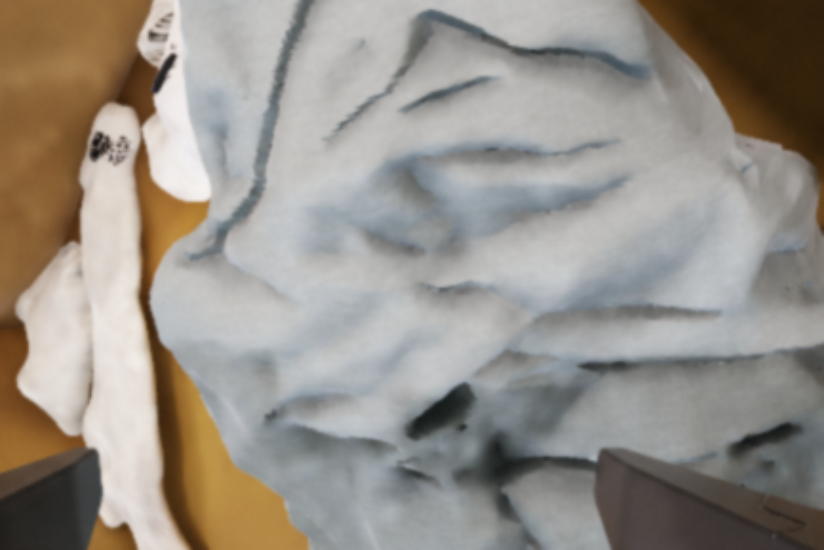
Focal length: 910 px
Looking through the wrist camera, the vertical separation between the gripper's forward line and the spot at column 392, row 86 is 0.054 meters up.
To center on the spot at column 392, row 86, the arm must translate right.
In the camera picture, the jaws need to travel toward the spot at column 345, row 157 by going up.
From the hand's current position, the spot at column 12, row 231 is to the left.
Measured along the approach axis, the fingertips are short of the spot at column 392, row 86 by 0.082 meters.
The distance from the camera to the spot at column 12, row 231 is 0.538 meters.
The spot at column 345, row 157 lies ahead of the gripper tips, along the gripper axis, by 0.072 meters.
